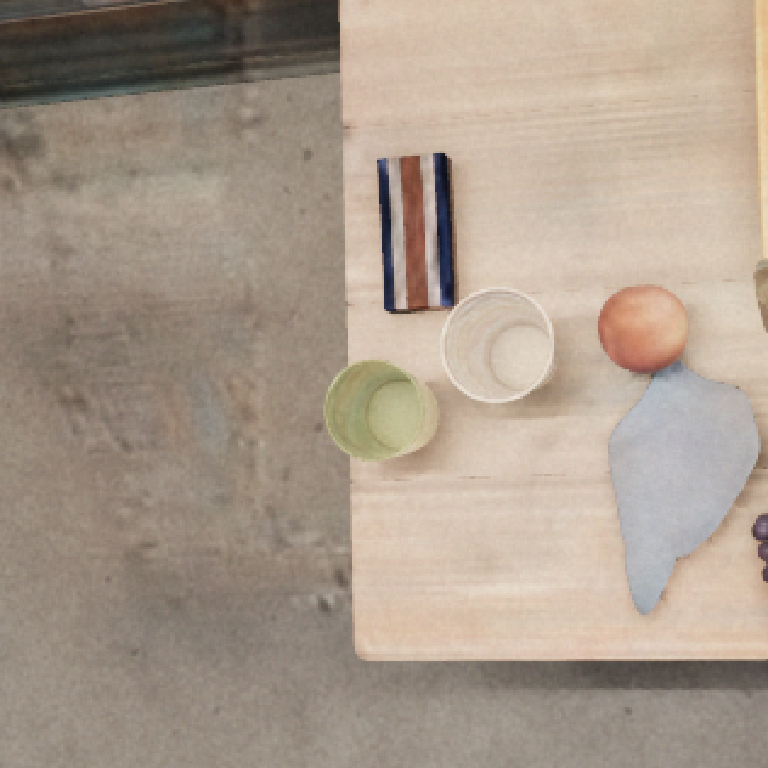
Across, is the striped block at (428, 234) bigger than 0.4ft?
No.
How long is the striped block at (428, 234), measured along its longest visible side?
0.4ft.
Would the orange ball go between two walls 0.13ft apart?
No.
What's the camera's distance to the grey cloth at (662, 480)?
4.1ft.
